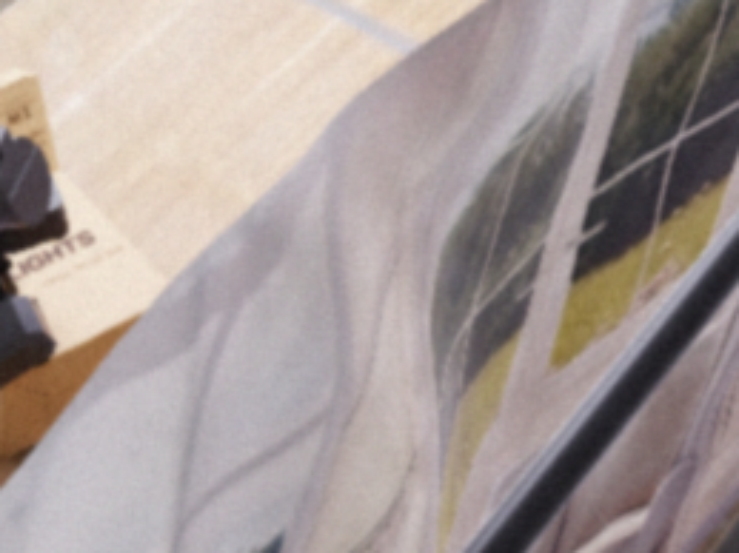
camera-to-point (x=420, y=126) distance:
3 feet
Distance (point (x=149, y=69), point (x=674, y=29)):
3 feet
range to point (x=634, y=138):
4 feet
nearer to lens (point (x=7, y=363) / point (x=301, y=466)):
point (x=301, y=466)
depth reading for point (x=149, y=69):
7 feet
point (x=674, y=29) depth value:
4 feet
point (x=517, y=135) distance to camera:
4 feet
